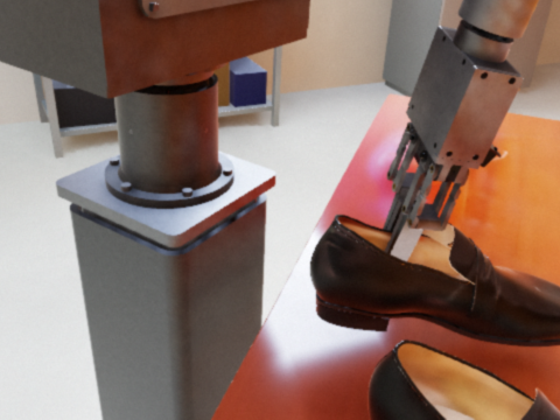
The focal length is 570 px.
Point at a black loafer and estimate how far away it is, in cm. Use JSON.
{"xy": [364, 277], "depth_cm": 47.3}
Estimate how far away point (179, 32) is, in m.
0.46
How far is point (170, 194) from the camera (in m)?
0.57
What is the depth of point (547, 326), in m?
0.50
